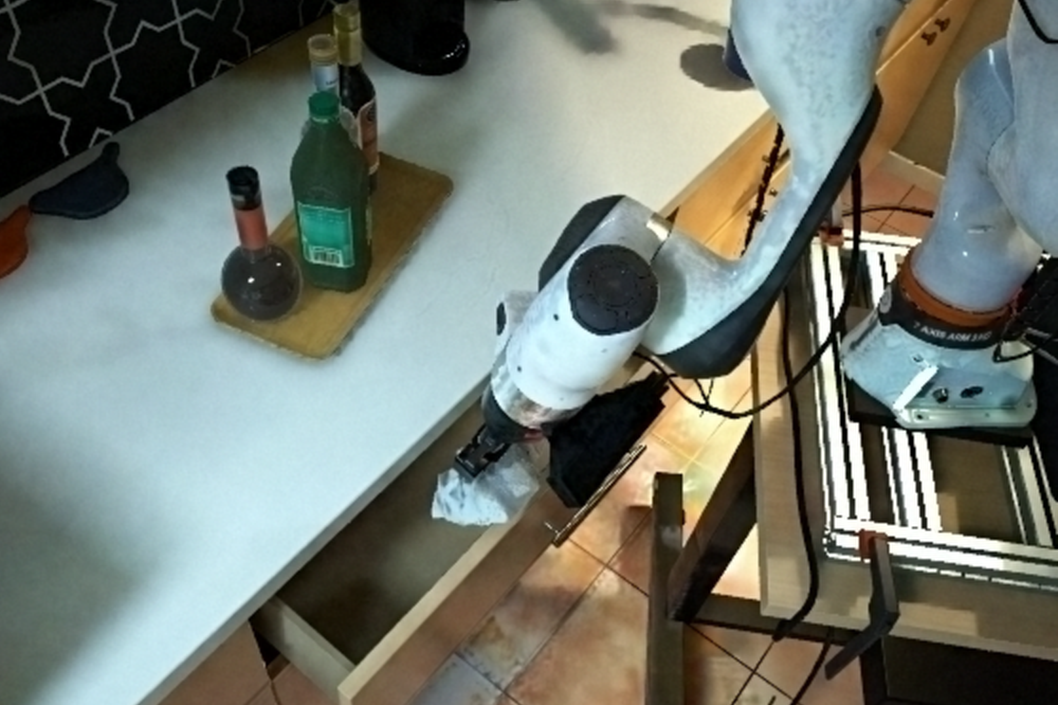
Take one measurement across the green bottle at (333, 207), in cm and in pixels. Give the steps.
Physical span ≈ 8.2 cm
Edge pixels: (295, 209), (369, 206)
Span in the image = √((369 − 295)² + (209 − 206)²) = 74 px
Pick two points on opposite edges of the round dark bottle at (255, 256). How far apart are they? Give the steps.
Physical span ≈ 7.2 cm
Edge pixels: (221, 274), (280, 245)
Span in the image = √((280 − 221)² + (274 − 245)²) = 66 px
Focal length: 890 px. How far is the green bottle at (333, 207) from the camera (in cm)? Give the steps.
Distance = focal length × physical span ÷ span in the image = 890 × 8.2 ÷ 74 = 98.6 cm
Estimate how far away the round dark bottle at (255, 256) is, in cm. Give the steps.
Distance = focal length × physical span ÷ span in the image = 890 × 7.2 ÷ 66 = 97.1 cm
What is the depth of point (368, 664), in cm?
87.0
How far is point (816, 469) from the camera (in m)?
1.096
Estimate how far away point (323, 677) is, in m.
1.001
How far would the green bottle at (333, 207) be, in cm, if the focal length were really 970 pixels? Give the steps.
Distance = focal length × physical span ÷ span in the image = 970 × 8.2 ÷ 74 = 107.5 cm
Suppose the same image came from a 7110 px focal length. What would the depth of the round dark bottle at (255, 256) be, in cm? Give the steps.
Distance = focal length × physical span ÷ span in the image = 7110 × 7.2 ÷ 66 = 775.6 cm
